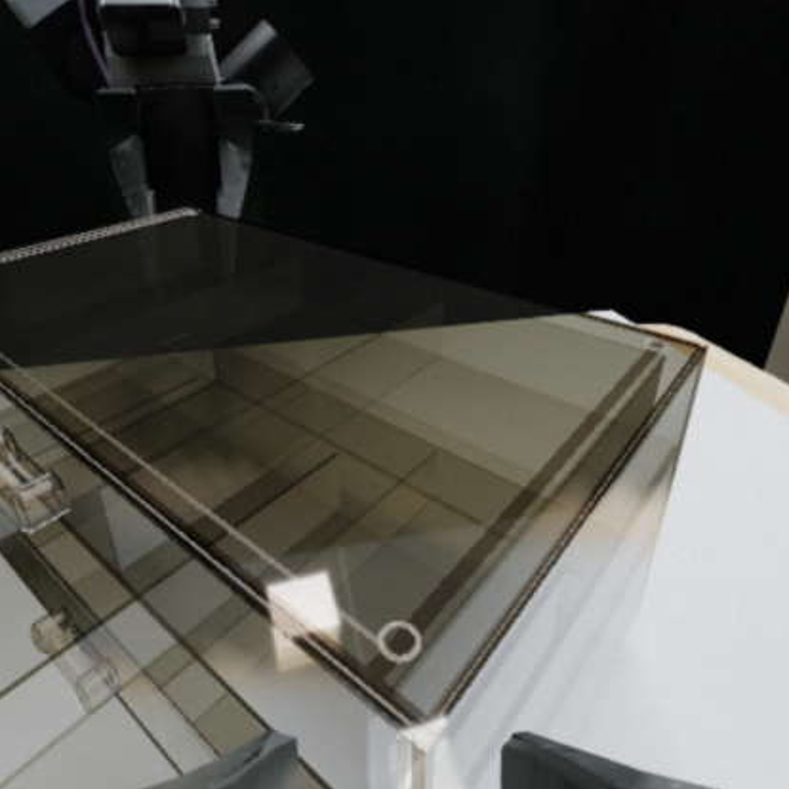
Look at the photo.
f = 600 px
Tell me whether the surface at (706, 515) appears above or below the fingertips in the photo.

Above.

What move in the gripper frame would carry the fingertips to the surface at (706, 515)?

14.8 cm right, then 6.0 cm down, then 16.3 cm forward.

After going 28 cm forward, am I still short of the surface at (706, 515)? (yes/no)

No.

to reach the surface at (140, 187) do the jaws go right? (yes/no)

No.

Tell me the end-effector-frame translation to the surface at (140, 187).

12.5 cm left, then 8.4 cm up, then 24.7 cm forward.

